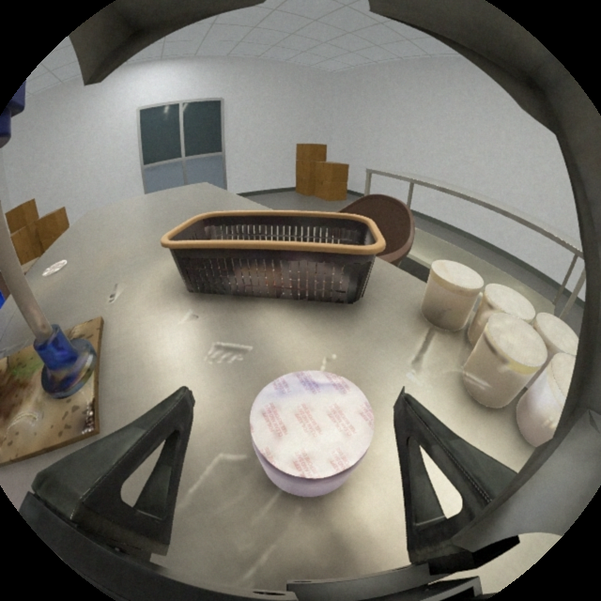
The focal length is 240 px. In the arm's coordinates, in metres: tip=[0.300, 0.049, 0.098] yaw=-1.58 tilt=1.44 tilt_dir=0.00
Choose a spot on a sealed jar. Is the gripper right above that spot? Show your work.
Sealed jar: pixel (295, 410)
Going straight down, the gripper lands at: (294, 421)
Offset right in the picture ≈ 0.000 m
Offset up in the picture ≈ 0.006 m
Picture right, in the arm's axes = (cos(yaw), sin(yaw)) = (cos(-1.58), sin(-1.58)) = (-0.009, -1.000)
Picture up, in the arm's axes = (-sin(yaw), cos(yaw)) = (1.000, -0.009)
Move = offset right × picture right + offset up × picture up = 0.000 × (-0.009, -1.000) + 0.006 × (1.000, -0.009) = (0.006, 0.000) m
New position = tip + move = (0.300, 0.049) + (0.006, 0.000) = (0.306, 0.049) m
Distance to move = √(0.006² + 0.000²) = 0.006 m
Lined up (within 0.02 m)? 0.006 < 0.02, so yes
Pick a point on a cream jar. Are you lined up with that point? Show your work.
Cream jar: pixel (483, 377)
Going straight down, the gripper lands at: (294, 421)
Offset right in the picture ≈ 0.153 m
Offset up in the picture ≈ 0.038 m
Picture right, in the arm's axes = (cos(yaw), sin(yaw)) = (cos(-1.58), sin(-1.58)) = (-0.009, -1.000)
Picture up, in the arm's axes = (-sin(yaw), cos(yaw)) = (1.000, -0.009)
Move = offset right × picture right + offset up × picture up = 0.153 × (-0.009, -1.000) + 0.038 × (1.000, -0.009) = (0.037, -0.153) m
New position = tip + move = (0.300, 0.049) + (0.037, -0.153) = (0.337, -0.104) m
Distance to move = √(0.037² + (-0.153)²) = 0.157 m
Lined up (within 0.02 m)? 0.157 ≥ 0.02, so no
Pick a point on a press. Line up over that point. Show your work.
Press: pixel (67, 371)
Going straight down, the gripper lands at: (294, 421)
Offset right in the picture ≈ -0.224 m
Offset up in the picture ≈ 0.024 m
Picture right, in the arm's axes = (cos(yaw), sin(yaw)) = (cos(-1.58), sin(-1.58)) = (-0.009, -1.000)
Picture up, in the arm's axes = (-sin(yaw), cos(yaw)) = (1.000, -0.009)
Move = offset right × picture right + offset up × picture up = -0.224 × (-0.009, -1.000) + 0.024 × (1.000, -0.009) = (0.026, 0.224) m
New position = tip + move = (0.300, 0.049) + (0.026, 0.224) = (0.326, 0.273) m
Distance to move = √(0.026² + 0.224²) = 0.226 m
Lined up to begin with (within 0.02 m)? 0.226 ≥ 0.02, so no
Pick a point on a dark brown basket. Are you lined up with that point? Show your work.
Dark brown basket: pixel (244, 260)
Going straight down, the gripper lands at: (294, 421)
Offset right in the picture ≈ -0.064 m
Offset up in the picture ≈ 0.182 m
Picture right, in the arm's axes = (cos(yaw), sin(yaw)) = (cos(-1.58), sin(-1.58)) = (-0.009, -1.000)
Picture up, in the arm's axes = (-sin(yaw), cos(yaw)) = (1.000, -0.009)
Move = offset right × picture right + offset up × picture up = -0.064 × (-0.009, -1.000) + 0.182 × (1.000, -0.009) = (0.183, 0.062) m
New position = tip + move = (0.300, 0.049) + (0.183, 0.062) = (0.483, 0.111) m
Distance to move = √(0.183² + 0.062²) = 0.193 m
Lined up (within 0.02 m)? 0.193 ≥ 0.02, so no
